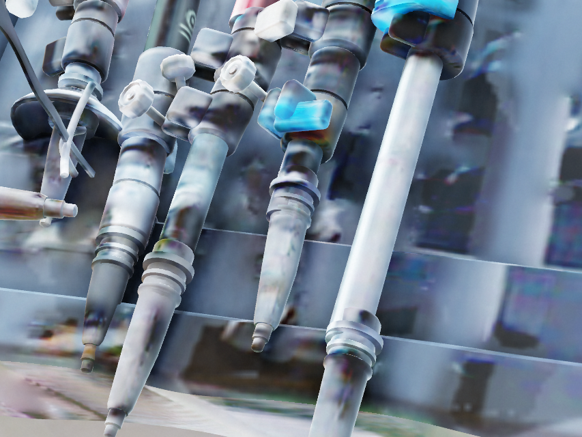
Q1. From where this photo was taken, how far away is the spot at pixel (155, 360)? I need it in centimetres. No need to be exact. Digits only.
A1. 52

Q2. Given 30cm, is the white pole seen at (433, 55) nearer the camera than that? Yes or no?
A2. No.

Q3. Which is further into the scene, the spot at pixel (492, 388) or the spot at pixel (1, 179)?
A3. spot at pixel (1, 179)

Q4. distance from camera to the spot at pixel (366, 244)? I need it in centimetres. No need to be exact. Digits only.
A4. 51

Q5. The spot at pixel (426, 222) is how far from the camera? I need it in centimetres. No need to be exact. Digits only.
A5. 57

Q6. Using depth, how far is the white pole seen at (433, 55) from the spot at pixel (366, 244)? I need it in centimetres. No need to be exact. Digits only.
A6. 9

Q7. In this picture, how far from the camera is the spot at pixel (542, 375)? I need it in centimetres. No need to be exact. Digits only.
A7. 50

Q8. The spot at pixel (142, 140): more than 100cm from the lens or not? Yes or no?
A8. No.

